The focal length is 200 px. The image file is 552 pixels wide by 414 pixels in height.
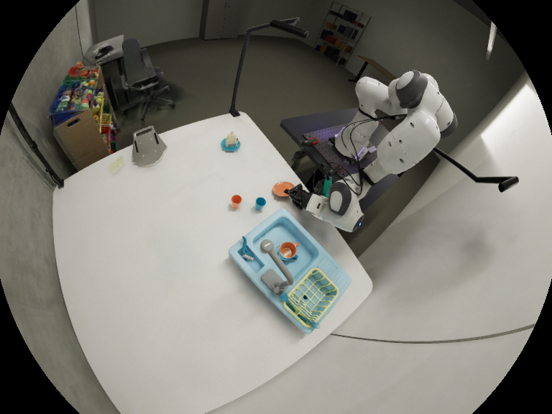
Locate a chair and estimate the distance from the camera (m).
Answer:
[132, 65], 1.163 m

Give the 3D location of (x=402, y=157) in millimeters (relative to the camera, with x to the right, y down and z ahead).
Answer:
(307, -121, 399)

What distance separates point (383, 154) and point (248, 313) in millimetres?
647

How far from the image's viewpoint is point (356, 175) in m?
0.645

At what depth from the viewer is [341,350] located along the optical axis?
1.558 feet

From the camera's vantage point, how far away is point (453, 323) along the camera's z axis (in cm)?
24.3

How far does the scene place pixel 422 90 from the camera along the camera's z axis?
31.6 centimetres

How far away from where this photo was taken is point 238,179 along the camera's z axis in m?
0.851

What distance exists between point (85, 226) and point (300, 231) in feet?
2.977

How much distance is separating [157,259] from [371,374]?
0.741 meters

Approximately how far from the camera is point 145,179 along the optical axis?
2.391ft

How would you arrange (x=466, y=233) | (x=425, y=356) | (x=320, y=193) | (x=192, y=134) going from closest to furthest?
(x=425, y=356)
(x=466, y=233)
(x=192, y=134)
(x=320, y=193)

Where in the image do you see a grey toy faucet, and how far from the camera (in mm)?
(271,278), 582 mm

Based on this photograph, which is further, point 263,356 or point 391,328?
point 263,356

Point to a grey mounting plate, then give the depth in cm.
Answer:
[149, 148], 78.0 cm

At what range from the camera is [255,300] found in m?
0.639

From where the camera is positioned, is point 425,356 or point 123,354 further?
point 123,354

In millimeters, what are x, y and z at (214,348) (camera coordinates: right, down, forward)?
(-207, 478, 519)

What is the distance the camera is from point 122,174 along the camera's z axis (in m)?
0.704

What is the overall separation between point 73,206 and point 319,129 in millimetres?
1323
